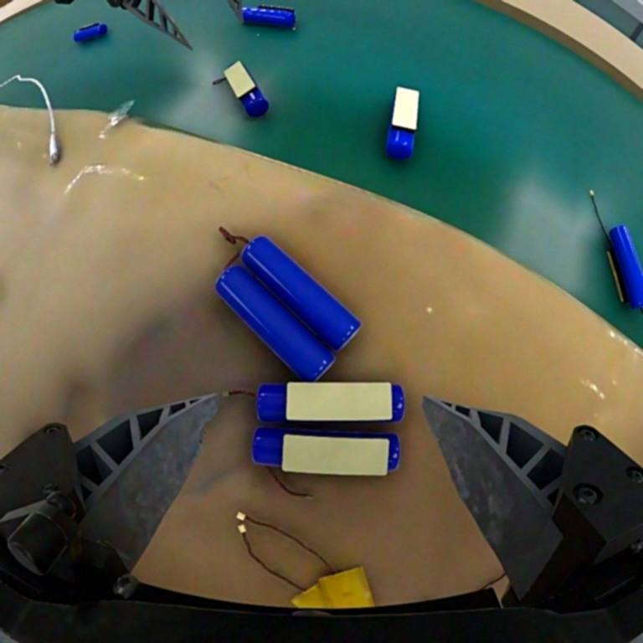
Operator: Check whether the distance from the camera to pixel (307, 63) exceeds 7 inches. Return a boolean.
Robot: true
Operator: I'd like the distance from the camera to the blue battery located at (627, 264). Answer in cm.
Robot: about 17.0 centimetres
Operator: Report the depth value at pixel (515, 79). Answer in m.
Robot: about 0.230 metres
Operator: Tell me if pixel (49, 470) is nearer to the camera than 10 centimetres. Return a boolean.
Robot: true
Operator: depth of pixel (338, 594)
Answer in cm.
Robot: about 12.8 centimetres
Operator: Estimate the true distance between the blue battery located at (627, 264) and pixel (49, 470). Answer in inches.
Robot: about 12.4 inches
